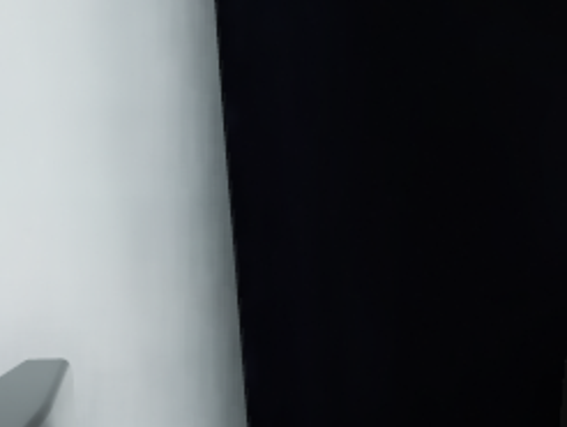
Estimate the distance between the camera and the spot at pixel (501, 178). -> 123mm
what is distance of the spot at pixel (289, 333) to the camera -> 117mm
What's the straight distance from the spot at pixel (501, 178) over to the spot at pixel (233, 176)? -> 28mm
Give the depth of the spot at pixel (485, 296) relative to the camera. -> 122mm
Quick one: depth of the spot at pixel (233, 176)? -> 117mm
